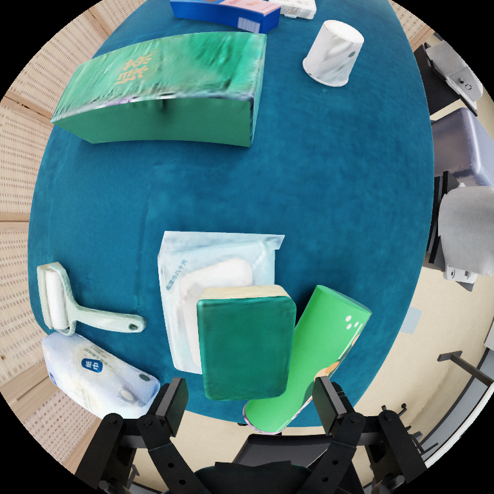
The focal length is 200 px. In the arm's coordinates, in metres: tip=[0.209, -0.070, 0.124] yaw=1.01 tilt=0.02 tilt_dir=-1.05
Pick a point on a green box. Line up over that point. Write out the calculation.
Green box: at (172, 103)
Spot straight below the gripper: (250, 360)
Offset right in the image ≈ -0.064 m
Offset up in the image ≈ 0.211 m
Image right, in the arm's axes = (cos(yaw), sin(yaw)) = (cos(1.01), sin(1.01)) = (0.532, 0.847)
Image up, in the arm's axes = (-sin(yaw), cos(yaw)) = (-0.847, 0.532)
Move = offset right × image right + offset up × image up = -0.064 × (0.532, 0.847) + 0.211 × (-0.847, 0.532) = (-0.213, 0.058) m
Goal = tip + move = (0.209, -0.070) + (-0.213, 0.058) = (-0.004, -0.012) m
Length of the move = √((-0.213)² + 0.058²) = 0.221 m
Lined up before moving (within 0.02 m)? 0.221 ≥ 0.02, so no
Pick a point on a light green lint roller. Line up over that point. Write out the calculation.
Light green lint roller: at (60, 307)
Spot straight below the gripper: (250, 360)
Offset right in the image ≈ -0.293 m
Offset up in the image ≈ -0.007 m (as if seen from straight overhead; perspective puts the point's pixel above the landing spot)
Image right, in the arm's axes = (cos(yaw), sin(yaw)) = (cos(1.01), sin(1.01)) = (0.532, 0.847)
Image up, in the arm's axes = (-sin(yaw), cos(yaw)) = (-0.847, 0.532)
Move = offset right × image right + offset up × image up = -0.293 × (0.532, 0.847) + (-0.007) × (-0.847, 0.532) = (-0.150, -0.252) m
Goal = tip + move = (0.209, -0.070) + (-0.150, -0.252) = (0.059, -0.322) m
Length of the move = √((-0.150)² + (-0.252)²) = 0.293 m
Lined up before moving (within 0.02 m)? 0.293 ≥ 0.02, so no
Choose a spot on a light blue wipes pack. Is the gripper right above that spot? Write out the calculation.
Light blue wipes pack: at (235, 260)
Spot straight below the gripper: (250, 360)
Offset right in the image ≈ -0.012 m
Offset up in the image ≈ 0.077 m
Image right, in the arm's axes = (cos(yaw), sin(yaw)) = (cos(1.01), sin(1.01)) = (0.532, 0.847)
Image up, in the arm's axes = (-sin(yaw), cos(yaw)) = (-0.847, 0.532)
Move = offset right × image right + offset up × image up = -0.012 × (0.532, 0.847) + 0.077 × (-0.847, 0.532) = (-0.072, 0.031) m
Goal = tip + move = (0.209, -0.070) + (-0.072, 0.031) = (0.137, -0.039) m
Length of the move = √((-0.072)² + 0.031²) = 0.078 m
Lined up (within 0.02 m)? 0.078 ≥ 0.02, so no
